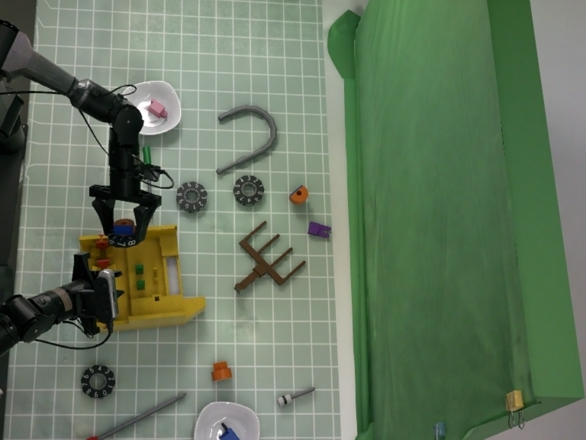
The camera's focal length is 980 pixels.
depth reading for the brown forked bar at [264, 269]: 206 centimeters
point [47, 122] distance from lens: 212 centimeters
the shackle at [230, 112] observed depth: 217 centimeters
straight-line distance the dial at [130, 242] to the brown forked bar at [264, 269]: 33 centimeters
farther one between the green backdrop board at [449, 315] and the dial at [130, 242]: The dial
